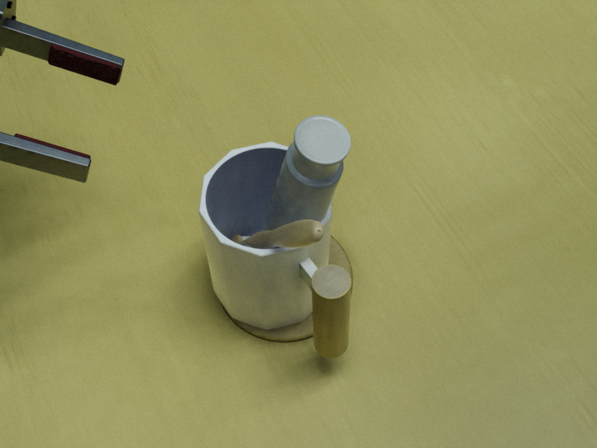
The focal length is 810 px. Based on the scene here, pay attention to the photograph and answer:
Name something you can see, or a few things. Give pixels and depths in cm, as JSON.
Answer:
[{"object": "round coaster", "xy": [289, 331], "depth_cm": 56.4}, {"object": "wooden toothbrush", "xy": [301, 235], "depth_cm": 41.9}]

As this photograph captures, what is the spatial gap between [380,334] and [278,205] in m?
0.144

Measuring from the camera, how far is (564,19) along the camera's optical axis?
0.730 meters

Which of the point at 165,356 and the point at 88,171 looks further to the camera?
the point at 165,356

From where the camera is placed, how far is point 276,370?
55.4cm

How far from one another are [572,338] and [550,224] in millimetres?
94

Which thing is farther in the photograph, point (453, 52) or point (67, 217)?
point (453, 52)

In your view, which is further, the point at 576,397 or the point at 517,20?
the point at 517,20

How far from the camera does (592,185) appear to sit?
0.635 m

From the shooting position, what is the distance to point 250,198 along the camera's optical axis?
22.11 inches

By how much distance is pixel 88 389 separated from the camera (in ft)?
1.794

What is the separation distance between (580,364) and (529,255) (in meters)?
0.089

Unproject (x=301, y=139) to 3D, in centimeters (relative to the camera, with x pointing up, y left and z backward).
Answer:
(4.5, -0.2, -42.8)

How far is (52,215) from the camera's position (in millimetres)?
619

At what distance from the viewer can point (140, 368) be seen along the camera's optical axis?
1.819 feet

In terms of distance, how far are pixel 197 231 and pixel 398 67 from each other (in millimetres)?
232

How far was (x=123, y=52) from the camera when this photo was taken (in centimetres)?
70.8

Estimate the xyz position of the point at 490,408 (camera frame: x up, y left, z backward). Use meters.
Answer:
(-0.123, -0.128, -0.540)
